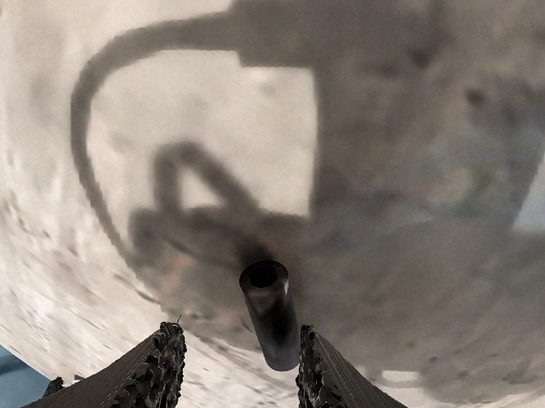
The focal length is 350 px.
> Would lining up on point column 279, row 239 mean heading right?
yes
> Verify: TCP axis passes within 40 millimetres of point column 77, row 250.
no
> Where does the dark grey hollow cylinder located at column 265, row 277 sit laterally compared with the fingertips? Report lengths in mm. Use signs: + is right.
7
